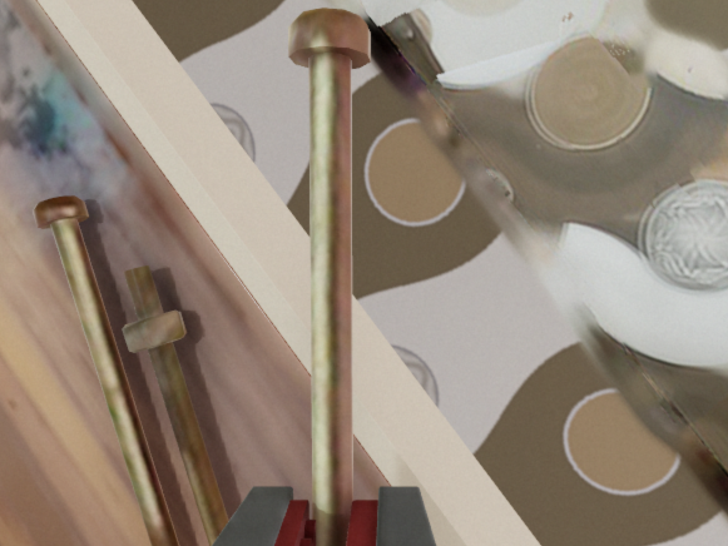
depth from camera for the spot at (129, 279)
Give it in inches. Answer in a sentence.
The spot at (129, 279) sits 4.1 inches from the camera.
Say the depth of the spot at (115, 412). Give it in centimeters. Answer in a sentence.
Along the camera's viewing axis, the spot at (115, 412) is 11.0 centimeters out.
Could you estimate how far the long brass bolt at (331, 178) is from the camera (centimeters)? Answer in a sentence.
Seen from the camera, the long brass bolt at (331, 178) lies at a depth of 6.2 centimeters.
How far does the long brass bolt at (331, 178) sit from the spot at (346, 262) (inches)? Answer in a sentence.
distance from the spot at (346, 262) to the long brass bolt at (331, 178) is roughly 0.4 inches
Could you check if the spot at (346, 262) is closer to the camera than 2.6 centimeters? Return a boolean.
false
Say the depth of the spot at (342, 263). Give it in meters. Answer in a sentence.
In camera coordinates, the spot at (342, 263) has a depth of 0.063 meters.
